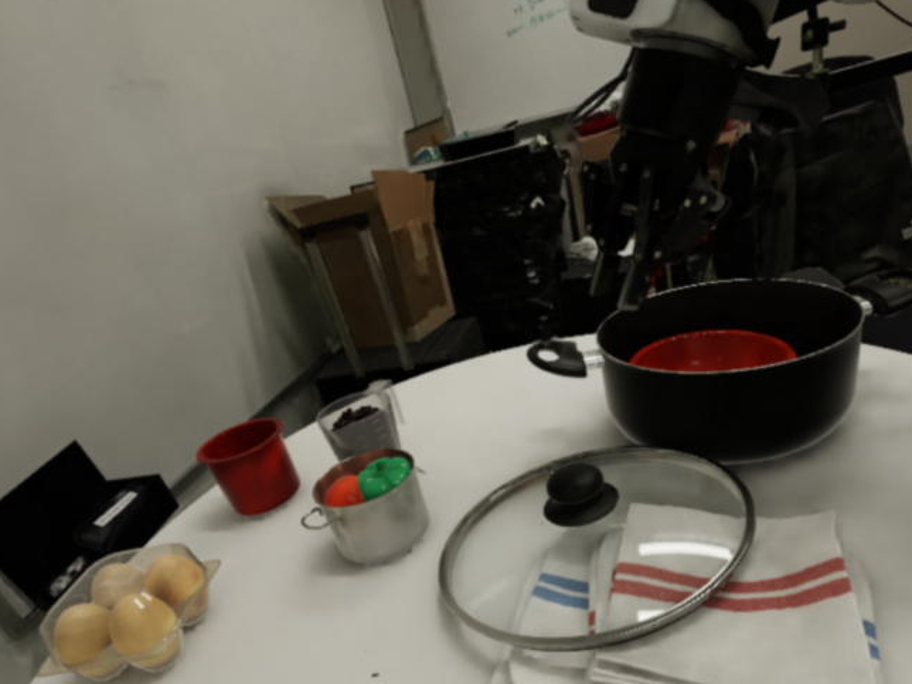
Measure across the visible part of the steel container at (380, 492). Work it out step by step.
Real size ~ 10.6 cm
Endpoints: (339, 550), (409, 454)
Apparent size = sqrt((409 - 339)**2 + (550 - 454)**2) = 119 px
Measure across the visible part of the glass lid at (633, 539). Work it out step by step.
Real size ~ 23.6 cm
Endpoints: (440, 588), (754, 509)
Apparent size = sqrt((754 - 440)**2 + (588 - 509)**2) = 324 px
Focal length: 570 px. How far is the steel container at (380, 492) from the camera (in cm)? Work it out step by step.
Distance = focal length * real size / apparent size = 570 * 10.6 / 119 = 50.8 cm
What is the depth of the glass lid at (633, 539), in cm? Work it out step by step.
Distance = focal length * real size / apparent size = 570 * 23.6 / 324 = 41.5 cm
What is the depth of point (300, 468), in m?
0.71
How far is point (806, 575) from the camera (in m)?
0.34
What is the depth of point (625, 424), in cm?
56.2
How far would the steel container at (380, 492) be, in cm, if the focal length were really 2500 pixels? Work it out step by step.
Distance = focal length * real size / apparent size = 2500 * 10.6 / 119 = 222.7 cm
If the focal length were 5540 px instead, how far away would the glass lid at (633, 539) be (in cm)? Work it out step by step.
Distance = focal length * real size / apparent size = 5540 * 23.6 / 324 = 403.5 cm
